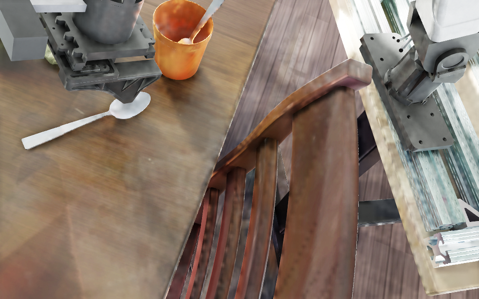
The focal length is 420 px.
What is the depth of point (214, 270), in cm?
54.8
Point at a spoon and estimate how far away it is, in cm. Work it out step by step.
Position in the image: (140, 106)
Edges: (21, 140), (150, 100)
Span in the image = √((150 − 21)² + (140 − 100)²) = 135 px
True span ≈ 16.0 cm
Depth = focal length × true span ÷ span in the image = 420 × 16.0 ÷ 135 = 49.8 cm
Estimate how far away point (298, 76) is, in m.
1.65
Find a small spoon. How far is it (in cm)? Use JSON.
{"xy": [210, 11], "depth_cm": 54.1}
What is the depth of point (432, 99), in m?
0.60
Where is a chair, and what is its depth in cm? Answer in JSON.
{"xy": [312, 241], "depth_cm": 36.1}
